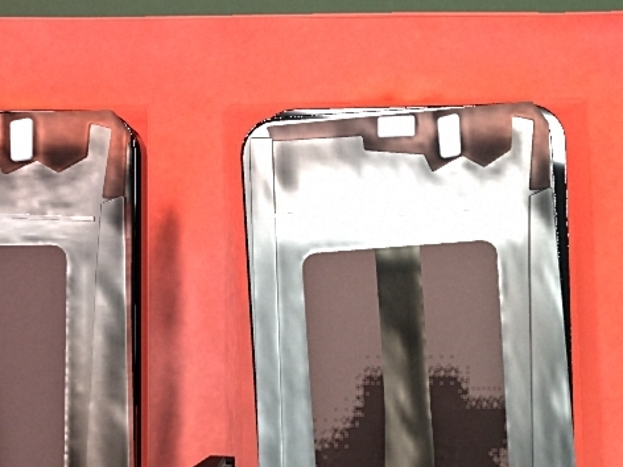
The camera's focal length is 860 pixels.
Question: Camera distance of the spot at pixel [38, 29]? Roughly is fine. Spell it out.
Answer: Twenty-one centimetres

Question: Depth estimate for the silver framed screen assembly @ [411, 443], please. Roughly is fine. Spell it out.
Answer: Twenty centimetres

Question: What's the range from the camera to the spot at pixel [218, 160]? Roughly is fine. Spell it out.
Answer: Twenty centimetres

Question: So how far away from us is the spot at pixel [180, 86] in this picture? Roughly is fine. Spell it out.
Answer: Twenty centimetres

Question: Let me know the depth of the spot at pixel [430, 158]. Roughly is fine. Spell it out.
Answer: Twenty centimetres

